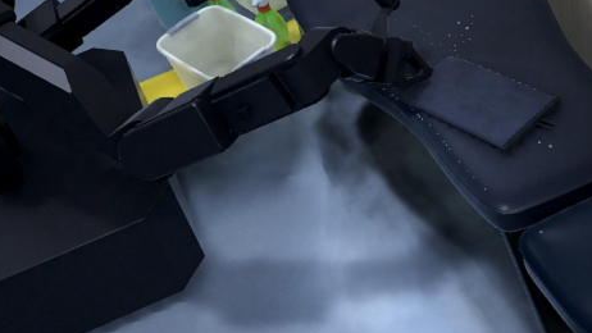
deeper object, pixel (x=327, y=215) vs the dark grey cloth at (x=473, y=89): pixel (x=327, y=215)
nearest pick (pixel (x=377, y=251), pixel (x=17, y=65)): pixel (x=17, y=65)
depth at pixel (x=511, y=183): 1.2 m
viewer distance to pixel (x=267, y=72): 1.2 m
